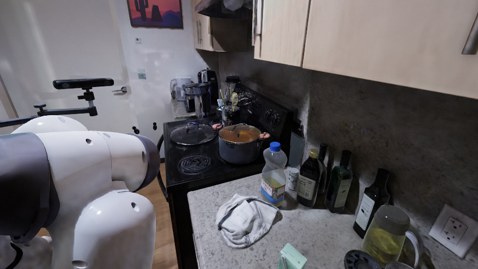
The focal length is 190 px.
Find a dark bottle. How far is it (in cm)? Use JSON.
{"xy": [313, 176], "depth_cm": 73.9}
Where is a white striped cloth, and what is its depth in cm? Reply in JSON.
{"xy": [252, 220], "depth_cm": 69.3}
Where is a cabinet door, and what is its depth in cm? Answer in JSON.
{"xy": [278, 35], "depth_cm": 59.3}
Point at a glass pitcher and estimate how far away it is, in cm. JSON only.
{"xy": [393, 224], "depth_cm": 53.9}
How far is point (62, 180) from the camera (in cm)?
21.0
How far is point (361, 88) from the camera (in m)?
0.681
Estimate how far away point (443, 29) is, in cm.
24.9
